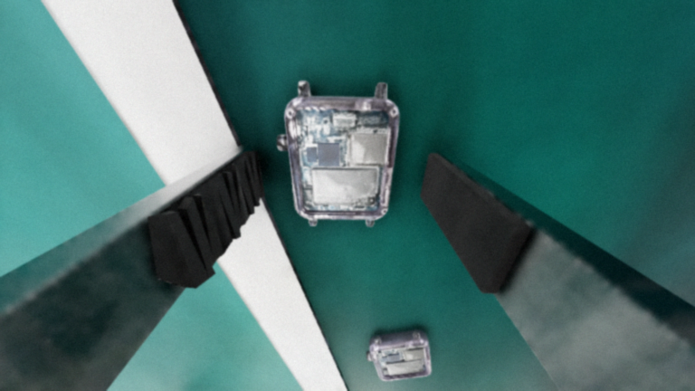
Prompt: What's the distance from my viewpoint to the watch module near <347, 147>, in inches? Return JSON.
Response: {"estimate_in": 3.1}

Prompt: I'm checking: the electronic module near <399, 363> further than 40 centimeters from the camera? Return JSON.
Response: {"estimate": false}

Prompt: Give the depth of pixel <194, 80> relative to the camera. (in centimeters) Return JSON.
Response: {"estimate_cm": 7.2}

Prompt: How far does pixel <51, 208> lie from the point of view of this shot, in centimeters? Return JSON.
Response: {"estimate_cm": 9.6}

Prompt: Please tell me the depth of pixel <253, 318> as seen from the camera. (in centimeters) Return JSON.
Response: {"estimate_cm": 13.6}

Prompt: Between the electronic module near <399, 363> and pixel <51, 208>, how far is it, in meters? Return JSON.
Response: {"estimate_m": 0.211}

